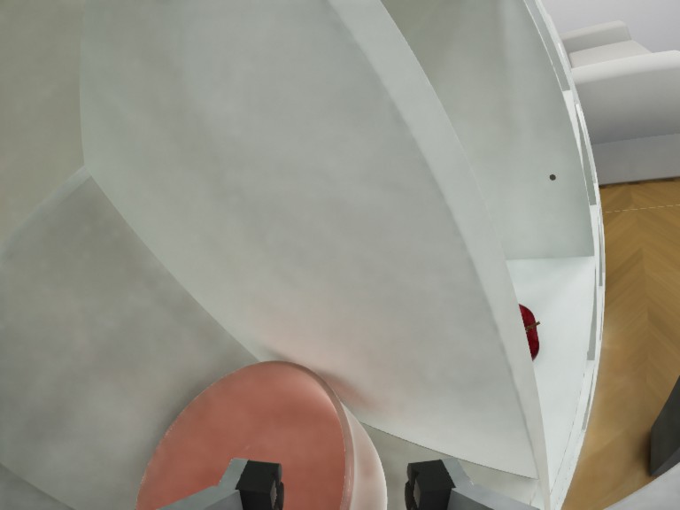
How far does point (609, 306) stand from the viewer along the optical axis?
32.53 inches

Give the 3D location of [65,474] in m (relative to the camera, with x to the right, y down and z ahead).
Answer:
(-0.180, 0.144, 0.119)

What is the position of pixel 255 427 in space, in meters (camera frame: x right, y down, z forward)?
(-0.056, 0.113, 0.185)

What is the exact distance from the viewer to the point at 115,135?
84 millimetres

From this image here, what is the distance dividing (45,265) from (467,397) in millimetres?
217

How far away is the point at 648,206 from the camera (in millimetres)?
951

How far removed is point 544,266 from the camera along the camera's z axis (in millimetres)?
339

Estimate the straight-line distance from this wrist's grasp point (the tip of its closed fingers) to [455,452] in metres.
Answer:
0.078

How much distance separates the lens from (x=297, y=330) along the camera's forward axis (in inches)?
4.32

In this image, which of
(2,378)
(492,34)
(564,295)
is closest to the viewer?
(2,378)

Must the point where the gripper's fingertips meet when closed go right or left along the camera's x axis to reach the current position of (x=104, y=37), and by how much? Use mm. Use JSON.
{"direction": "left", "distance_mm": 57}

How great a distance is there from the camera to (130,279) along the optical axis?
0.559 feet

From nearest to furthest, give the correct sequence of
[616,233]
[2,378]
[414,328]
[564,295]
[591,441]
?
[414,328], [2,378], [564,295], [591,441], [616,233]

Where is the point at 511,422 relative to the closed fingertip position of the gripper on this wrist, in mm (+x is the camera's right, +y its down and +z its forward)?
(47, -22, -10)

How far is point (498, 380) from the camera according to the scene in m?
0.060

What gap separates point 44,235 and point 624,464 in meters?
1.109

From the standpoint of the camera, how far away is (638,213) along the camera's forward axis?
0.971 meters

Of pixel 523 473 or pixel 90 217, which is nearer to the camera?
pixel 523 473

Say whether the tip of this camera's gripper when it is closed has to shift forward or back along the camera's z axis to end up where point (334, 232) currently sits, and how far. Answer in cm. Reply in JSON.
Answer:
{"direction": "back", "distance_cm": 2.7}

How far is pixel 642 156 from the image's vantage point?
971mm

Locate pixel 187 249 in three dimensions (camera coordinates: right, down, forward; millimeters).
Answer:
(-62, -2, 120)

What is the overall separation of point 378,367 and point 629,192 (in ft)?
5.676

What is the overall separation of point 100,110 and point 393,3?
281 millimetres

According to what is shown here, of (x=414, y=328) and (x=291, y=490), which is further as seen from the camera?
(x=291, y=490)

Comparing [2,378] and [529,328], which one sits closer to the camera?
[2,378]

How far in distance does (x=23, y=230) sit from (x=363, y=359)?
0.199 metres

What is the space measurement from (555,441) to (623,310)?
980mm
